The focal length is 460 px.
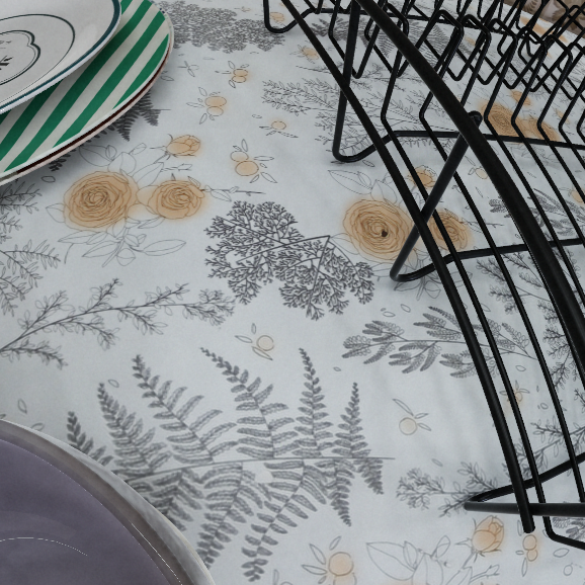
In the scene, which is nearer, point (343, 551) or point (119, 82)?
point (343, 551)

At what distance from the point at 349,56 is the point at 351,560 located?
21.4 cm

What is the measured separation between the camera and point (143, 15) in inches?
11.14

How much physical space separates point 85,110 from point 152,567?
23.2cm

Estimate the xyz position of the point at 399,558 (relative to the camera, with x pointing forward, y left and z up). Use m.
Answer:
(0.166, -0.048, -0.109)

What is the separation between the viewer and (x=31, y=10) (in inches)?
10.55

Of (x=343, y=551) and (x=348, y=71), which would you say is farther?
(x=348, y=71)

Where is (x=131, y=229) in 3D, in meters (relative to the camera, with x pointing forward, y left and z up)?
(0.217, 0.079, 0.033)

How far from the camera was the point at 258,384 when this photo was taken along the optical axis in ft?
0.629

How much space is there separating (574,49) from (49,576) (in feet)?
2.206

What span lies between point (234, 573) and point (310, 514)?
0.128 feet

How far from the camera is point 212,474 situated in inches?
6.72

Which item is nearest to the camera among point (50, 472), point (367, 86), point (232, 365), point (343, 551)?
point (50, 472)

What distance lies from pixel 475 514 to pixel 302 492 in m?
0.083

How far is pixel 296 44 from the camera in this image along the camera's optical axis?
1.038ft

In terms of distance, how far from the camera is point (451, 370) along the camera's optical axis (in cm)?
21.1

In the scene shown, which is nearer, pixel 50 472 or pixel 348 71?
pixel 50 472

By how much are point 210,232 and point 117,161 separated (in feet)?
0.237

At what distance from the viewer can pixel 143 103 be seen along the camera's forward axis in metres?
0.262

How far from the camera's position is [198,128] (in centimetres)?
25.7

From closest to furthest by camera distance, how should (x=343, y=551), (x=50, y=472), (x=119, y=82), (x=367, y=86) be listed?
(x=50, y=472)
(x=343, y=551)
(x=119, y=82)
(x=367, y=86)

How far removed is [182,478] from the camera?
168 mm

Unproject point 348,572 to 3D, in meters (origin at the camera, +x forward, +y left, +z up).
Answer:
(0.161, -0.025, -0.112)
